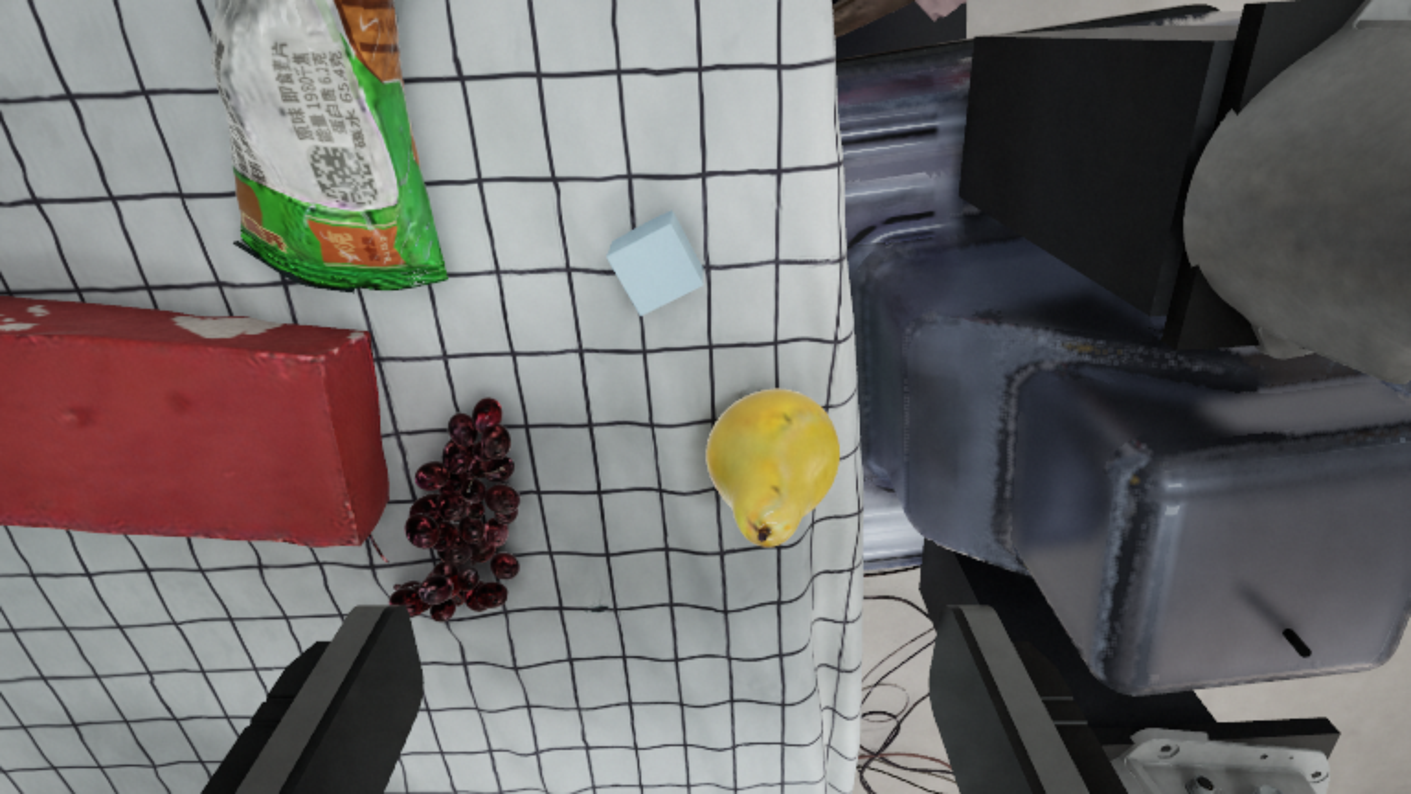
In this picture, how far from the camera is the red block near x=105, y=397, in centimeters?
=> 36.7 cm.
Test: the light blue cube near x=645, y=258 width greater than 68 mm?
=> No.
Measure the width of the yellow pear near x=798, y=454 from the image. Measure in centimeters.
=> 7.3 cm.
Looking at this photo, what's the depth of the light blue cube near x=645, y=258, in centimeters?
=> 35.0 cm.
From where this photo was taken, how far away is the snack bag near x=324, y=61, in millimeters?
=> 296 mm.
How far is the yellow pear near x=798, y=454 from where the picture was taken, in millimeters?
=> 371 mm.
